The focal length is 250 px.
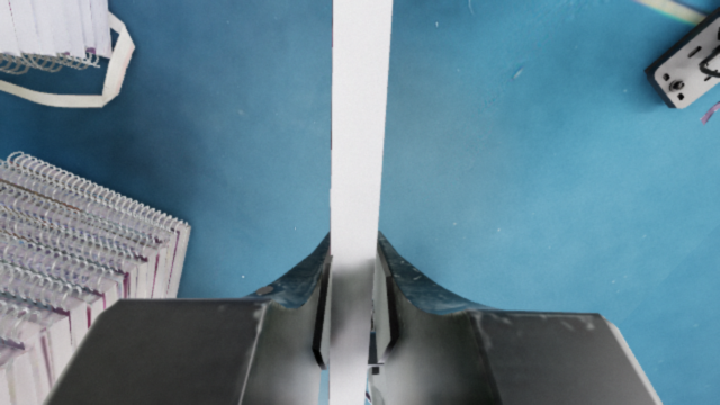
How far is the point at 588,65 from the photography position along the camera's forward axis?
13.54 inches

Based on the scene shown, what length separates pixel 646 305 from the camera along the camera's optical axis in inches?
18.47

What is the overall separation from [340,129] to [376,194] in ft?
0.088

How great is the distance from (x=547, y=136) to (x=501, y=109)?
0.083 metres

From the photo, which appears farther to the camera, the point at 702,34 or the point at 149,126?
the point at 149,126

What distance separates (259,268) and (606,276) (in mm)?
647

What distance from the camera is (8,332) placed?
230 mm

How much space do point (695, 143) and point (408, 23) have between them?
0.452 metres

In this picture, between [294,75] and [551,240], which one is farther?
[551,240]

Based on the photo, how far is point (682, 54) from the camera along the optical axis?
314 mm

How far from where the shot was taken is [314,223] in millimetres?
460

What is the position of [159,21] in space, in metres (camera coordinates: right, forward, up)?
(-0.289, 0.363, 0.260)

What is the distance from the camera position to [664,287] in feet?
1.488

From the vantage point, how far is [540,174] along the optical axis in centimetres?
40.0

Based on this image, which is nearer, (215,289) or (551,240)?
(551,240)

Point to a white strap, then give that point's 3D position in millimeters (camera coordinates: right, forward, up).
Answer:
(126,52), at (-342, 370, 220)

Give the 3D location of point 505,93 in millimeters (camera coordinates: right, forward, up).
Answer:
(210, 363, 156)

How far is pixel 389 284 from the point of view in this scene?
3.41 inches
